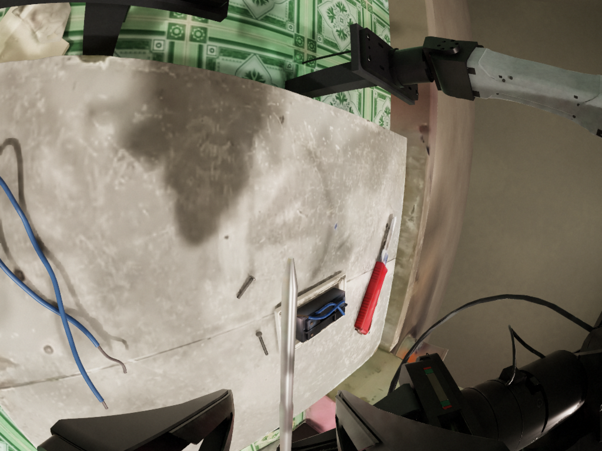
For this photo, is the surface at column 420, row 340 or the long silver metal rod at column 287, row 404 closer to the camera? long silver metal rod at column 287, row 404
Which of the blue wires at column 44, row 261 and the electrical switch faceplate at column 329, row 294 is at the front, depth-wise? blue wires
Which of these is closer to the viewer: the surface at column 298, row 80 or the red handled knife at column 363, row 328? red handled knife at column 363, row 328
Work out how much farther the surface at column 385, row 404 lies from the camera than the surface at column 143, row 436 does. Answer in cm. 7.3
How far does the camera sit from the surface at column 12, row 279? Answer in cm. 8.8
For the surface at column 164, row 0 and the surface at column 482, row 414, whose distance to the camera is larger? surface at column 164, row 0
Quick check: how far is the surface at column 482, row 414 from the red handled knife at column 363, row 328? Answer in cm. 31.7
